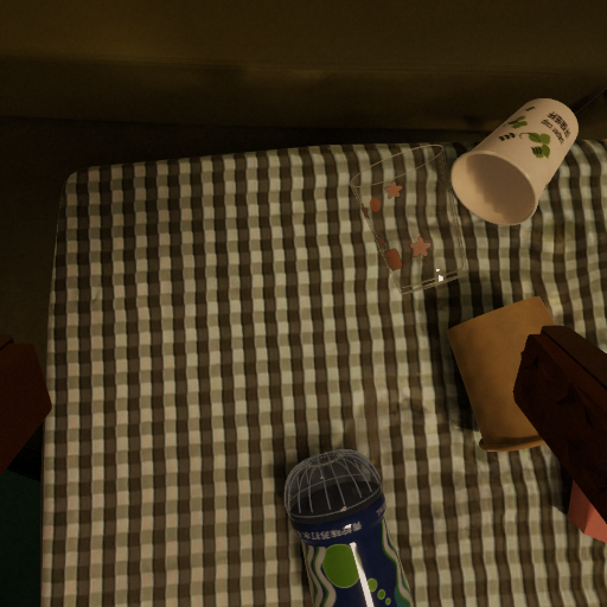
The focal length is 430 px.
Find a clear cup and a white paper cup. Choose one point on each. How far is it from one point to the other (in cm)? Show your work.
Clear cup: pixel (396, 202), depth ≈ 31.3 cm
White paper cup: pixel (537, 138), depth ≈ 32.3 cm
Difference in the image plane ≈ 11.8 cm
Depth difference = 32.3 − 31.3 = 1.0 cm
Distance = √(difference in the image plane² + depth difference²) = √(11.8² + 1.0²) = 11.8 cm
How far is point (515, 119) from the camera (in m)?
0.341
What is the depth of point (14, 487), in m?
0.558
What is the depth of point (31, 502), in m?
0.556
